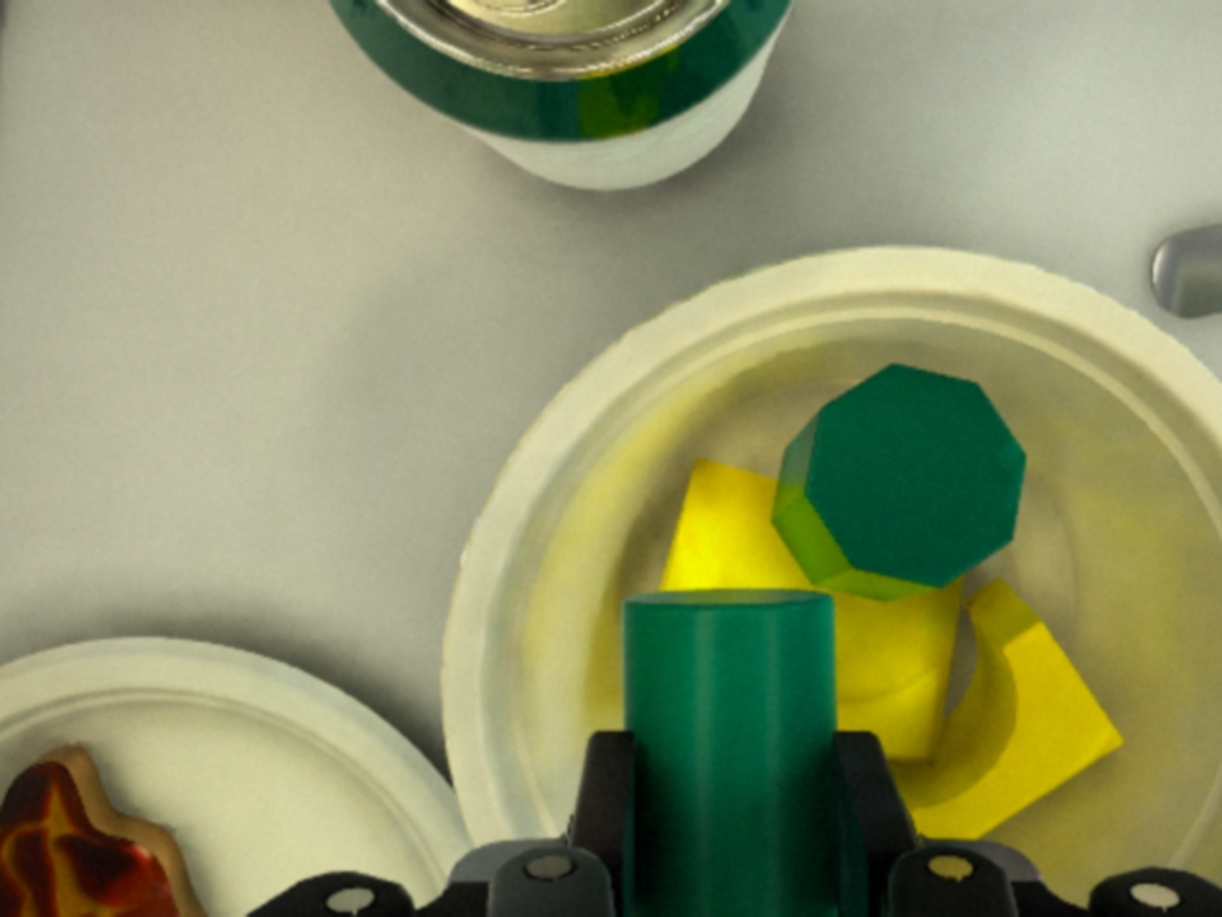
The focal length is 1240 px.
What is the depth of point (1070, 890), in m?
0.24
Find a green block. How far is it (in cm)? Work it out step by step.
Pixel: (907, 459)
Endpoints: (837, 397), (957, 577)
Size in pixels = sqrt((957 - 837)^2 + (577 - 397)^2) = 216 px
Real size ≈ 3.8 cm
Distance from the camera = focal length * real size / size in pixels = 1240 * 3.8 / 216 = 21.8 cm
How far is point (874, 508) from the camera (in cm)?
21.7
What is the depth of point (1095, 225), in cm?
26.1
